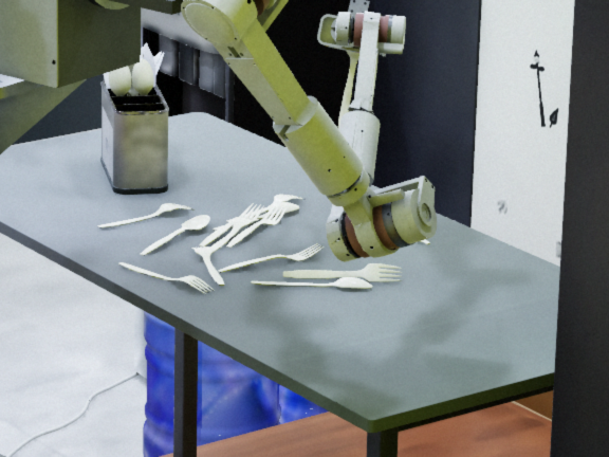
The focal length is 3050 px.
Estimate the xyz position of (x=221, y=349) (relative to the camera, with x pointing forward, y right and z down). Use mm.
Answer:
(4079, -111, 162)

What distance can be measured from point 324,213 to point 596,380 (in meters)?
0.877

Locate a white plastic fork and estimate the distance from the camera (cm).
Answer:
(207, 252), 437.3 cm

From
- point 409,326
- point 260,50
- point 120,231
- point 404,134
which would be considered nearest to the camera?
point 260,50

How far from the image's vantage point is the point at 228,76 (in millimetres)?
5903

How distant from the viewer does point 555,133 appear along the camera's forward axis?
5.648 m

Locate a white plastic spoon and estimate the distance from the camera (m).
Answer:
(143,72), 4.693 m

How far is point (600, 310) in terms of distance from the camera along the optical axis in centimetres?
377.5

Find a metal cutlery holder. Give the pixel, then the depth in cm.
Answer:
[123, 116], 460.2 cm

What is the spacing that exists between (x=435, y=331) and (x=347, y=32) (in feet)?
1.383

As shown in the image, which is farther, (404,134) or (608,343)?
(404,134)

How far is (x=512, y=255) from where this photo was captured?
442.6 centimetres

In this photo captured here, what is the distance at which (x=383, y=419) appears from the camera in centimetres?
383.6

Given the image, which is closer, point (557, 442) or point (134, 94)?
point (557, 442)

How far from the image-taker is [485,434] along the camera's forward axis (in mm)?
5705

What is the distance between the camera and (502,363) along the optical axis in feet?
13.192

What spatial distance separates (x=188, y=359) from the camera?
5.120 meters

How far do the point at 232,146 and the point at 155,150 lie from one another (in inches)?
11.19

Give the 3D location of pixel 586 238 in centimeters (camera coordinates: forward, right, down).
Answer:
(377.1, 34.7, 1.2)

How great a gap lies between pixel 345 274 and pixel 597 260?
0.627 meters
